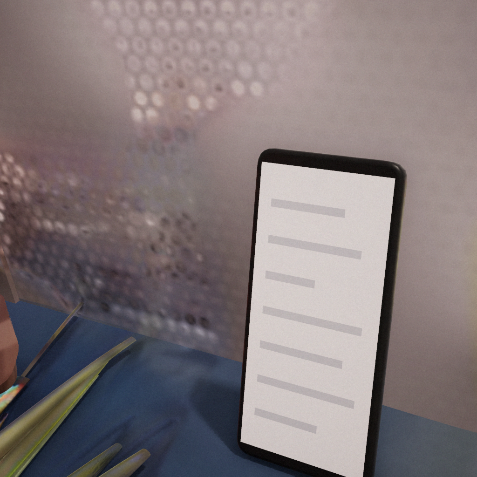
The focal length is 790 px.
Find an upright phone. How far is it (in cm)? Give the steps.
Pixel: (323, 259)
Opposite edges: (299, 472), (334, 154)
Size in the image = sqrt((334 - 299)**2 + (472 - 154)**2) = 320 px
Physical size ~ 15.9 cm
Depth = focal length * physical size / size in the image = 790 * 15.9 / 320 = 39.3 cm
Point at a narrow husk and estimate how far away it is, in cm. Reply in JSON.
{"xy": [11, 394], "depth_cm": 47.1}
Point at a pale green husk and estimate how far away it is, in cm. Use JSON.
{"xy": [13, 444], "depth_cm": 42.8}
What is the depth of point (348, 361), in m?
0.373
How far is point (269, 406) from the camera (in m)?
0.399
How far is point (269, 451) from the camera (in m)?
0.403
